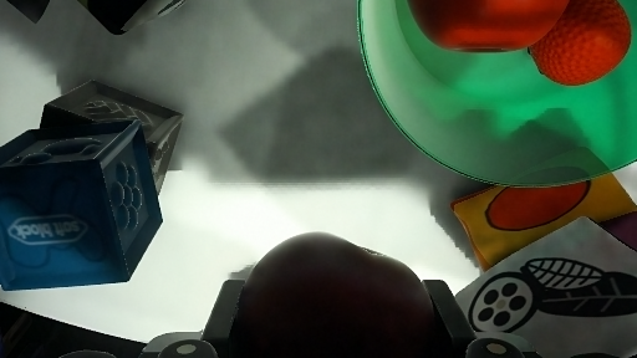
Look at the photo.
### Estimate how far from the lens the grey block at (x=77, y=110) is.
0.264 metres

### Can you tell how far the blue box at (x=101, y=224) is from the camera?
0.214 metres

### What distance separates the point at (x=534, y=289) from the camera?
0.219 metres

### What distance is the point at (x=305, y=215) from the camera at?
0.329 metres

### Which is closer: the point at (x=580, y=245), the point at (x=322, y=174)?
the point at (x=580, y=245)

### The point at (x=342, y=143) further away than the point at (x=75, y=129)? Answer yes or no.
yes

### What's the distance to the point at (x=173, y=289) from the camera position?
0.351 metres

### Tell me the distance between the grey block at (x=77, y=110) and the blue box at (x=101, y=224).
0.079 metres

